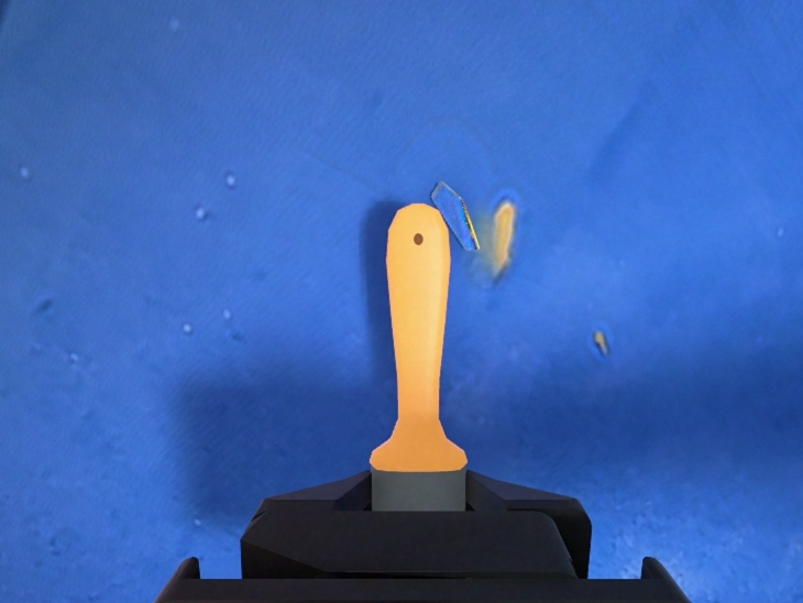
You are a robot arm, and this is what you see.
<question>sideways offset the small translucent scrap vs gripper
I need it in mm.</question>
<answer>9 millimeters to the right</answer>
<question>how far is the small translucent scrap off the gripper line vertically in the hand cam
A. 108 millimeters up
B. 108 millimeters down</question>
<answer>A</answer>
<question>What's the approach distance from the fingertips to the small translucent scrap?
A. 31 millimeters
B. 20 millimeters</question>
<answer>B</answer>
